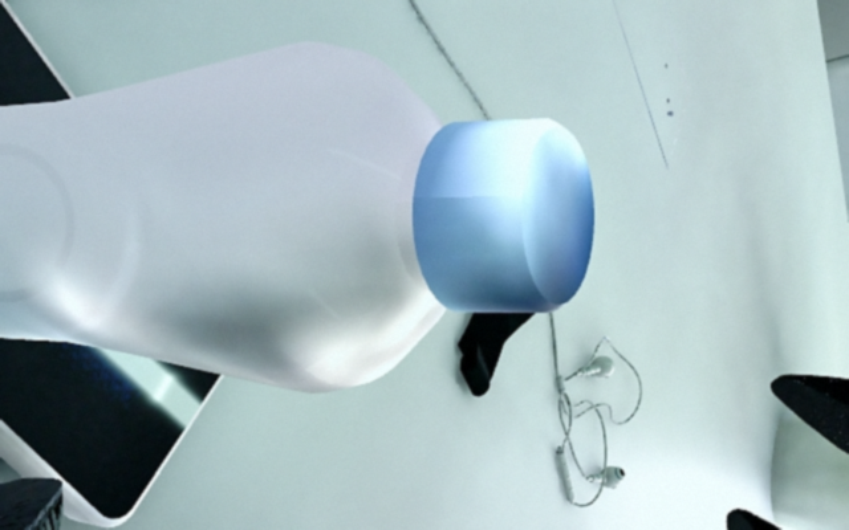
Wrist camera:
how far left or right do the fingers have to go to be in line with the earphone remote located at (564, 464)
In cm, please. Right 11.8 cm.
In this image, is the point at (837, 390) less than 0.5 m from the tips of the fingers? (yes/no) Yes.
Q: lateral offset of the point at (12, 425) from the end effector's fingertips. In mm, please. Left 33 mm.
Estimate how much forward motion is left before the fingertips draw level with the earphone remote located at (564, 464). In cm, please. 36.5 cm.
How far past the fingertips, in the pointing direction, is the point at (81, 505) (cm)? 4.9 cm.
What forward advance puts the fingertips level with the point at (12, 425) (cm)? 3.1 cm.
